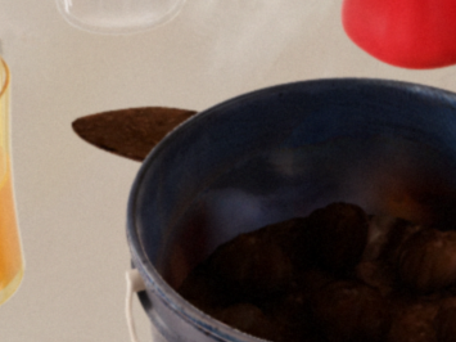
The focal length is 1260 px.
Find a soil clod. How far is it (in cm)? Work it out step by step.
Location: (438, 269)
Edge pixels: (434, 229), (434, 293)
Apparent span = 293 − 229 = 64 px
Real span ≈ 2.6 cm
Depth = focal length × real span / apparent span = 1260 × 2.6 / 64 = 51.2 cm
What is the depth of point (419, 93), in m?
0.507
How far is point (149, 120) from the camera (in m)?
0.747
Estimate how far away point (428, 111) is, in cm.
50.9
